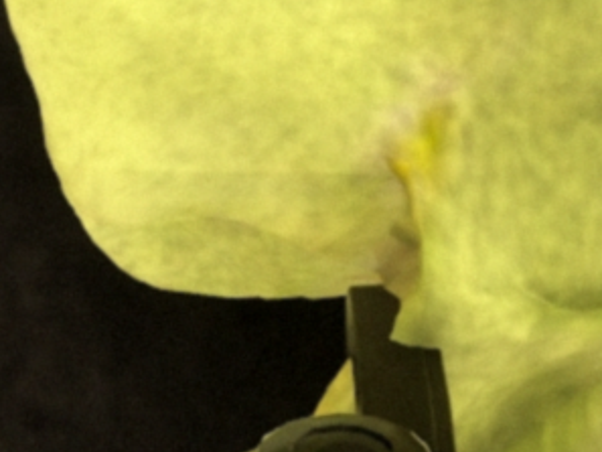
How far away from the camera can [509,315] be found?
15.0cm

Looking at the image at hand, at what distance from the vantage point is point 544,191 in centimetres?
14.6

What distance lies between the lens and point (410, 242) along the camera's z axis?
6.27 inches

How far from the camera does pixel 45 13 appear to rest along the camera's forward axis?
0.142m

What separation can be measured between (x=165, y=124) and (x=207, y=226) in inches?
1.11

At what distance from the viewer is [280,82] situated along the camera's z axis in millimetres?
144

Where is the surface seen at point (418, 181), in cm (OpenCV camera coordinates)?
(1.0, -0.4, 14.7)

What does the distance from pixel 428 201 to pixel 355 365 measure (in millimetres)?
15

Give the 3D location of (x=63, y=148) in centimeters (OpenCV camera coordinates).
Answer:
(-2.1, -0.7, 15.8)

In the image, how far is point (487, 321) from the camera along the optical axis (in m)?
0.149

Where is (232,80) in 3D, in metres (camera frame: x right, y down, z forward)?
(-0.006, -0.012, 0.145)

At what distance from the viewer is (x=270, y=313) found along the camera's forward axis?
211mm

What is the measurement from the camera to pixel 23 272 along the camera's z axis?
0.209 metres

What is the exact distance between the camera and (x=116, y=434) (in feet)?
0.702

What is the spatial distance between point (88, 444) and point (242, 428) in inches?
0.72
